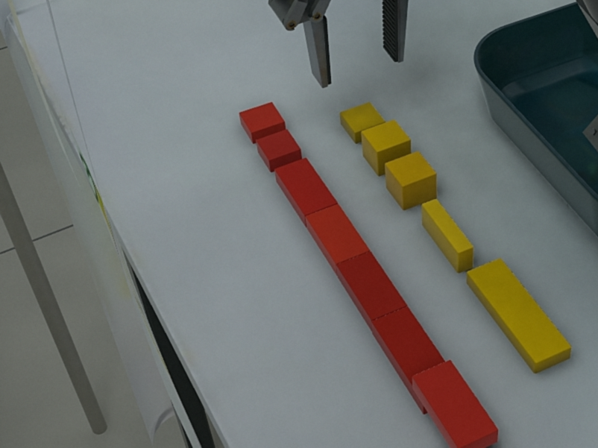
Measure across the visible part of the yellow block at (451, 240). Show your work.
Real size ≈ 5.9 cm
Opposite edges: (424, 203), (471, 268)
Size in pixels = √((471 − 424)² + (268 − 203)²) = 80 px
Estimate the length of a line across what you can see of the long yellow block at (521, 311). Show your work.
Real size ≈ 3.0 cm
Opposite edges: (500, 328), (536, 301)
Size in pixels = √((536 − 500)² + (328 − 301)²) = 45 px
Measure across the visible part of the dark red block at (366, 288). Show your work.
Real size ≈ 3.0 cm
Opposite edges: (351, 299), (387, 275)
Size in pixels = √((387 − 351)² + (299 − 275)²) = 43 px
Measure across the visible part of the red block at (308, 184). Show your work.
Real size ≈ 3.0 cm
Opposite edges: (288, 199), (320, 177)
Size in pixels = √((320 − 288)² + (199 − 177)²) = 39 px
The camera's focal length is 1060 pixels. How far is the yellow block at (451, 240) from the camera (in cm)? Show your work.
Depth = focal length × real size ÷ size in pixels = 1060 × 5.9 ÷ 80 = 78.2 cm
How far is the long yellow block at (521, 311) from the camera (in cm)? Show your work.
Depth = focal length × real size ÷ size in pixels = 1060 × 3.0 ÷ 45 = 70.7 cm
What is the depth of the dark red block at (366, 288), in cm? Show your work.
Depth = focal length × real size ÷ size in pixels = 1060 × 3.0 ÷ 43 = 74.0 cm
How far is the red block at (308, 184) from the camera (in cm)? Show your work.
Depth = focal length × real size ÷ size in pixels = 1060 × 3.0 ÷ 39 = 81.5 cm
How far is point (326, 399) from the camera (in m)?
0.677
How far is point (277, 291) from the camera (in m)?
0.744
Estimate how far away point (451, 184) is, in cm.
81.4
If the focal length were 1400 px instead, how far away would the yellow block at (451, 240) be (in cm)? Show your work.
Depth = focal length × real size ÷ size in pixels = 1400 × 5.9 ÷ 80 = 103.2 cm
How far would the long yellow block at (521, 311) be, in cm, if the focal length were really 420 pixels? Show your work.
Depth = focal length × real size ÷ size in pixels = 420 × 3.0 ÷ 45 = 28.0 cm
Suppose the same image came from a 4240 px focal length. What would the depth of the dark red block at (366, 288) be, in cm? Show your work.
Depth = focal length × real size ÷ size in pixels = 4240 × 3.0 ÷ 43 = 295.8 cm
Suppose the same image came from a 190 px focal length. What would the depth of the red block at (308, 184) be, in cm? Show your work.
Depth = focal length × real size ÷ size in pixels = 190 × 3.0 ÷ 39 = 14.6 cm
